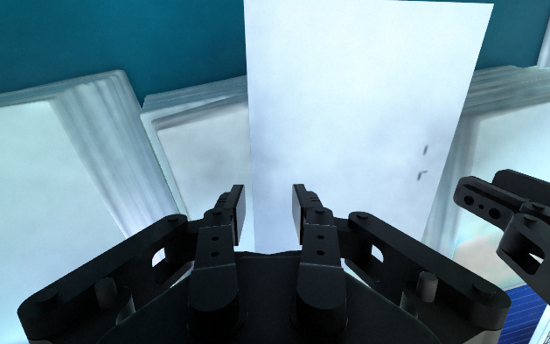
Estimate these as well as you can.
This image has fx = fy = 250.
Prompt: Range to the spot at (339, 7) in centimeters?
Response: Roughly 15.8 centimeters from the viewpoint.

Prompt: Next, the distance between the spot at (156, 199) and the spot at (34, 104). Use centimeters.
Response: 14.1 centimeters or so.

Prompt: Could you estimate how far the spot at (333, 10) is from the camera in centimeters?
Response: Looks like 15.8 centimeters.

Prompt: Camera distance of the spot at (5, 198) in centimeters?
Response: That's 20.1 centimeters.

